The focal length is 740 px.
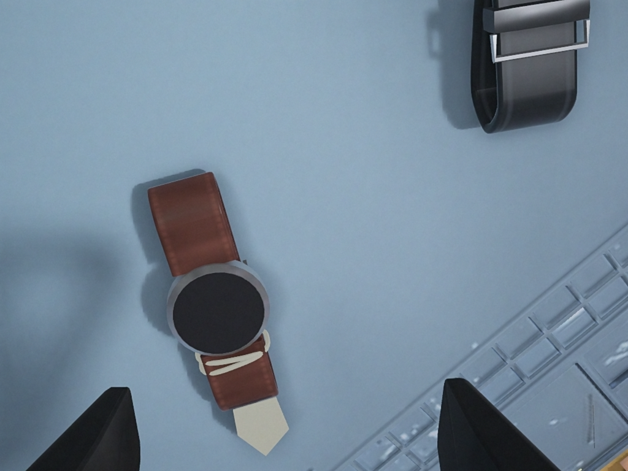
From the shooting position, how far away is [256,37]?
19.2 cm

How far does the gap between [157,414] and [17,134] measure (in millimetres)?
93

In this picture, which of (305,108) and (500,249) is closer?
(305,108)

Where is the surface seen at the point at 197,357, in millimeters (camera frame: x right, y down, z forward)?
(-33, 35, 212)

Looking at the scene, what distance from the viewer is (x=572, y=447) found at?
10.41 inches

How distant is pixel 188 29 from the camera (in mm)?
189

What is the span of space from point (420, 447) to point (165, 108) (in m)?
0.141

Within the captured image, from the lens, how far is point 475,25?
0.195m

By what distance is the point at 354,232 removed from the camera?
0.217 m

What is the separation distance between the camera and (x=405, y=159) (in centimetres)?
21.1

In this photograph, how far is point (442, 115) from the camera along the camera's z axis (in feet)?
0.683

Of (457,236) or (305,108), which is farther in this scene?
(457,236)

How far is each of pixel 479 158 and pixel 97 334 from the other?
0.122m

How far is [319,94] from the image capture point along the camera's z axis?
200 mm

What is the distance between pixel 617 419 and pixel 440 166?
4.77 inches

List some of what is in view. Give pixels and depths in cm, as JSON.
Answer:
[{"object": "black strap watch", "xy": [513, 78], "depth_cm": 18.6}, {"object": "brown strap watch", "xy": [236, 310], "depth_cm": 20.1}]

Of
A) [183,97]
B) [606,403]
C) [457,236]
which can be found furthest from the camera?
[606,403]

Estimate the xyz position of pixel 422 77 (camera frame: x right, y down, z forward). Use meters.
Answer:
(0.030, -0.043, 0.203)
